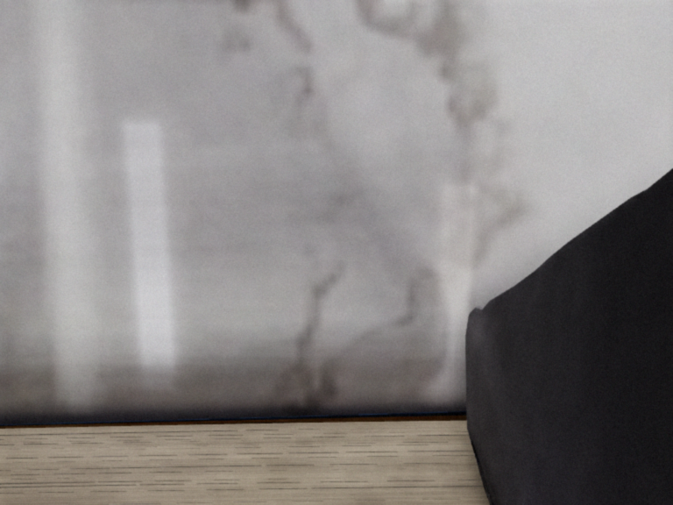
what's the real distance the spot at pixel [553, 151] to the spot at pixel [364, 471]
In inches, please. It's about 2.0 in.
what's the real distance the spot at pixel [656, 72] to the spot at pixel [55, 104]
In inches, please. It's about 3.2 in.
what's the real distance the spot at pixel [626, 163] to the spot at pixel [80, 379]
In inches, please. It's about 3.3 in.
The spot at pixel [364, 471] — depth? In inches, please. Its depth is about 3.1 in.
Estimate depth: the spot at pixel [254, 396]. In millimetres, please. The depth is 94 mm.
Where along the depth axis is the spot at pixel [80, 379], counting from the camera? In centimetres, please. Its depth is about 9.2 cm.
